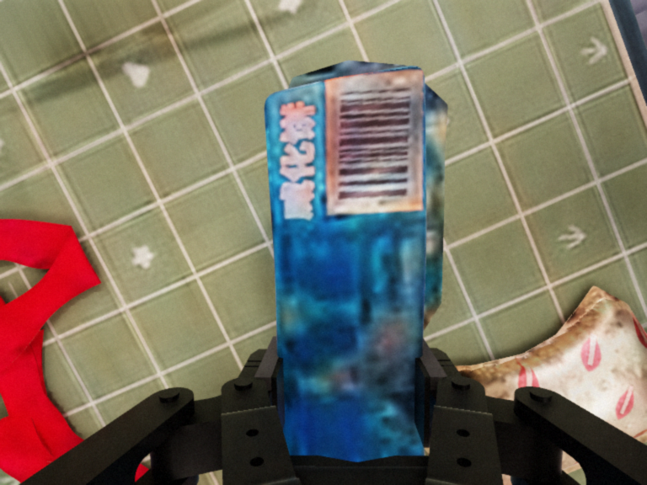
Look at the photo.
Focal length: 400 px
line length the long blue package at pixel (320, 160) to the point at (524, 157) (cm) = 17.8
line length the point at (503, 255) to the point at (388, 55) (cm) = 14.2
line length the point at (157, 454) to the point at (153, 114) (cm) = 20.5
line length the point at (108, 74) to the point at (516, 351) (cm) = 30.8
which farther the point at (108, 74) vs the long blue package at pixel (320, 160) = point at (108, 74)
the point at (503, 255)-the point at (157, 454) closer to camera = point at (157, 454)
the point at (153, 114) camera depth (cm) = 24.6
